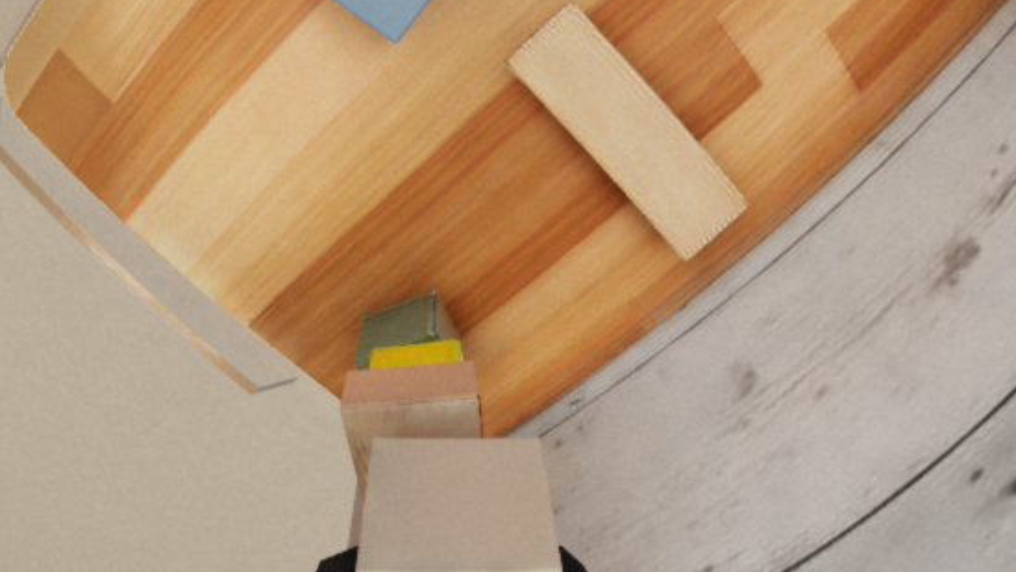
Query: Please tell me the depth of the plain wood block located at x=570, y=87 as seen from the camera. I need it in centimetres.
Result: 20.0cm.
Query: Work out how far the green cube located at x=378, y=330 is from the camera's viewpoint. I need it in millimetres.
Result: Around 224mm.
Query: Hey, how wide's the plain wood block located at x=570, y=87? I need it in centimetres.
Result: Best guess: 2.9cm.
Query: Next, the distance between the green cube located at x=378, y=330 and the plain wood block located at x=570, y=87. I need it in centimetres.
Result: Around 10.4cm, point to point.
